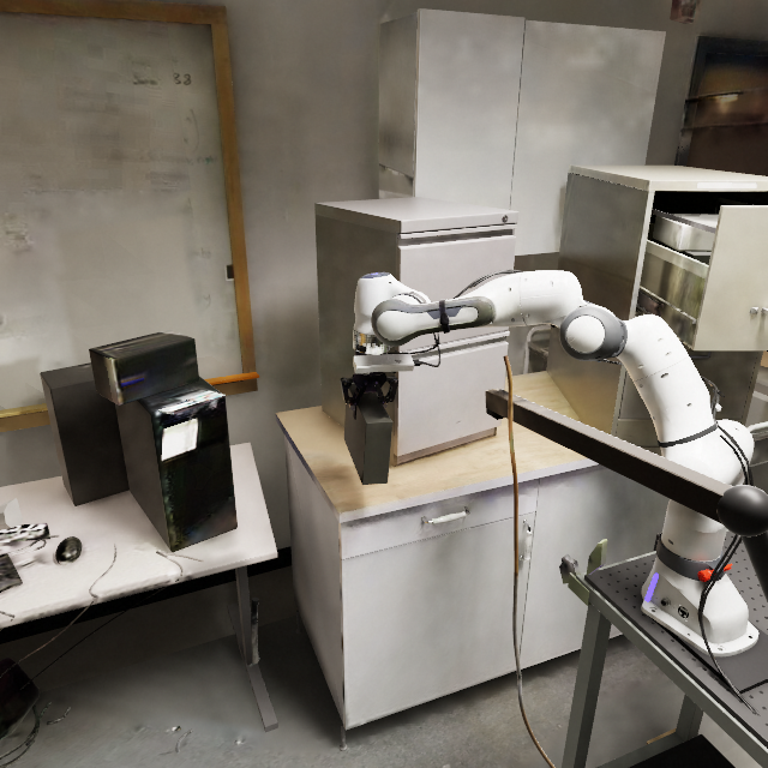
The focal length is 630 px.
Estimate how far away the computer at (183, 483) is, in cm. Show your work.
True size ≈ 45.1 cm
Endpoints: (168, 390), (194, 544)
Apparent size = sqrt((194 - 168)^2 + (544 - 390)^2) = 156 px
Distance = focal length * true size / apparent size = 630 * 45.1 / 156 = 182.1 cm
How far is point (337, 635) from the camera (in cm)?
179.1
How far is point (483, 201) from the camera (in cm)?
216.1
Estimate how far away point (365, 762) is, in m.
1.88
